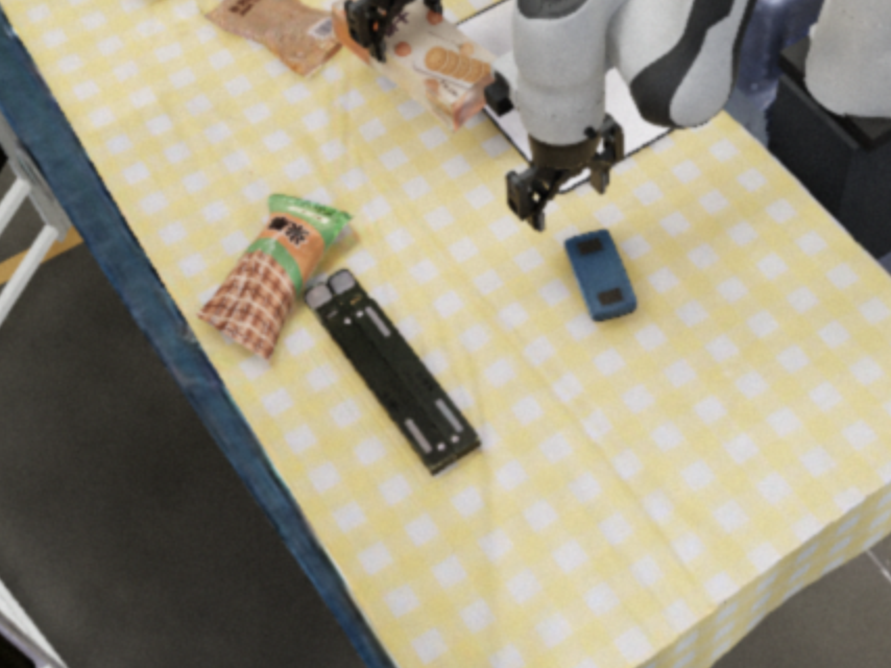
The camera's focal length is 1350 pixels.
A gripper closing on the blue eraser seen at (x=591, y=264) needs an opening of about 0.06 m.
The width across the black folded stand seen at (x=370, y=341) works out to 0.06 m.
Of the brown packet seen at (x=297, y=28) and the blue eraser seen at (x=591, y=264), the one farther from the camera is the brown packet.
